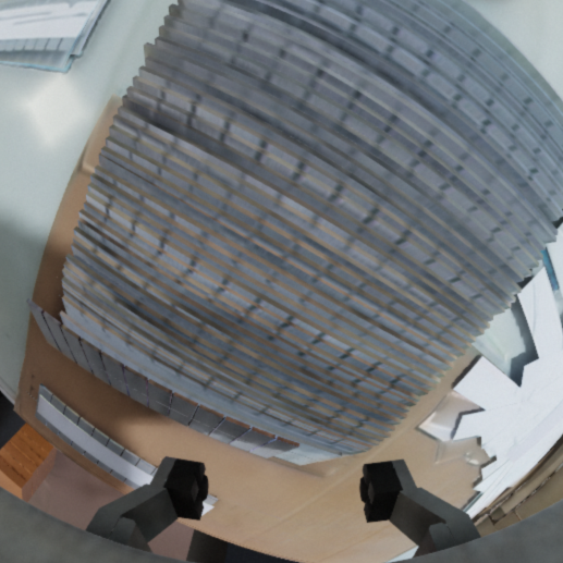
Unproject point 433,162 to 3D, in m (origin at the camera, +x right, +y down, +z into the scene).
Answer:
(0.038, -0.029, 0.065)

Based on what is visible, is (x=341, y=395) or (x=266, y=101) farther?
(x=341, y=395)

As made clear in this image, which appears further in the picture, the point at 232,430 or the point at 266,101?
the point at 232,430

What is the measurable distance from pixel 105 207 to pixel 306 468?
0.152m

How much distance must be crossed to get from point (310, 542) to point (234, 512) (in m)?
0.071

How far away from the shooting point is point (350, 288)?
0.265 ft

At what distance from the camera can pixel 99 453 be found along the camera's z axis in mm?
145

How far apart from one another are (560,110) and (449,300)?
7.4cm

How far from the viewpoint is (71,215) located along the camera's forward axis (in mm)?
107

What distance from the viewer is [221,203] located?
7.6 cm

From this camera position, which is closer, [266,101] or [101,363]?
[266,101]

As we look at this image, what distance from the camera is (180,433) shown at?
13.7 cm

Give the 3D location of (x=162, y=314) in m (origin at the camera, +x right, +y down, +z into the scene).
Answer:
(-0.038, 0.011, 0.092)

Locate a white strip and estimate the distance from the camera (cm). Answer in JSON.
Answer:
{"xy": [110, 456], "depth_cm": 14.4}

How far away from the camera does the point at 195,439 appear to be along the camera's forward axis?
13.8 centimetres

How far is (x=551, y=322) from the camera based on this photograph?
0.365 ft

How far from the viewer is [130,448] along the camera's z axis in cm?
14.5

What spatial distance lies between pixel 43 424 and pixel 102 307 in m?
0.152
